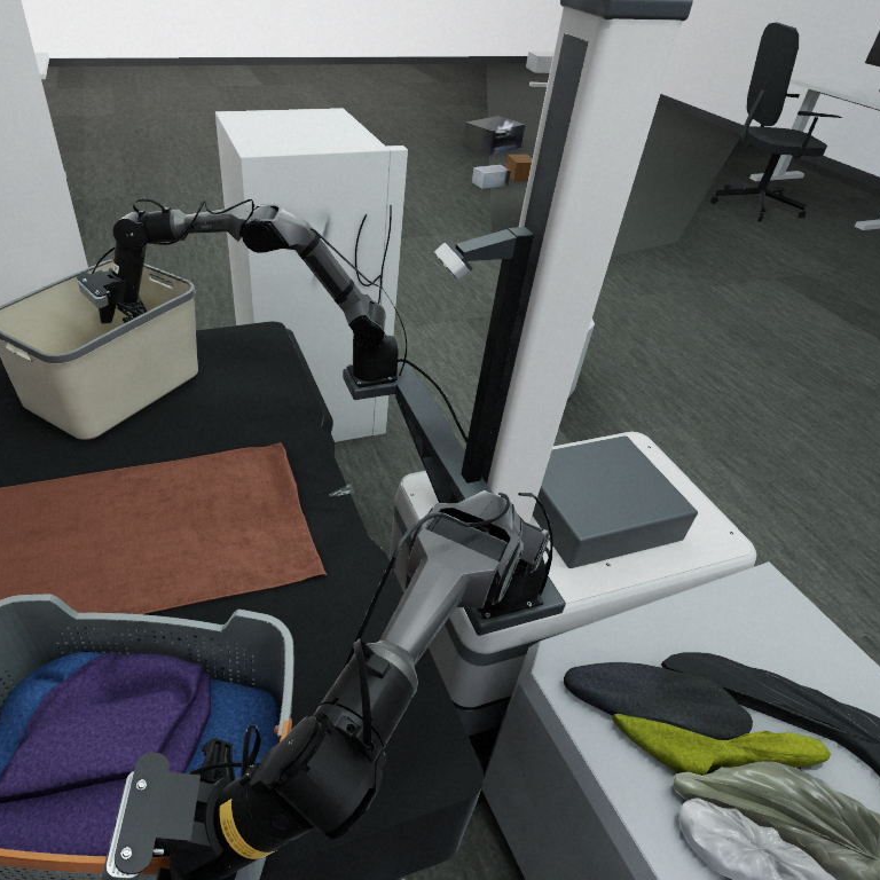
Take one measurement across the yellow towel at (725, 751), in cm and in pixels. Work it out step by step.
Real span ≈ 29.5 cm
Endpoints: (633, 741), (822, 762)
Span in pixels = √((822 - 633)² + (762 - 741)²) = 190 px
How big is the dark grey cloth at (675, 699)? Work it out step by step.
Real span ≈ 30.2 cm
Endpoints: (564, 675), (751, 717)
Span in pixels = √((751 - 564)² + (717 - 675)²) = 192 px
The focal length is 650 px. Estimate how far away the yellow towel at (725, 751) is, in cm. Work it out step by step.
Distance = focal length · real span / span in pixels = 650 · 29.5 / 190 = 100.9 cm
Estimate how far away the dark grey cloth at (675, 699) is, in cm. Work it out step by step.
Distance = focal length · real span / span in pixels = 650 · 30.2 / 192 = 102.2 cm
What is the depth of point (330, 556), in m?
1.084
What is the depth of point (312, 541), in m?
1.102
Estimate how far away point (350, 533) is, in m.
1.125
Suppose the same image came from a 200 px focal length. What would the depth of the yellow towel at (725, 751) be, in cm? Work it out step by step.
Distance = focal length · real span / span in pixels = 200 · 29.5 / 190 = 31.1 cm
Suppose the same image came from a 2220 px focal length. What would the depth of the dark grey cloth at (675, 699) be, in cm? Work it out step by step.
Distance = focal length · real span / span in pixels = 2220 · 30.2 / 192 = 349.2 cm
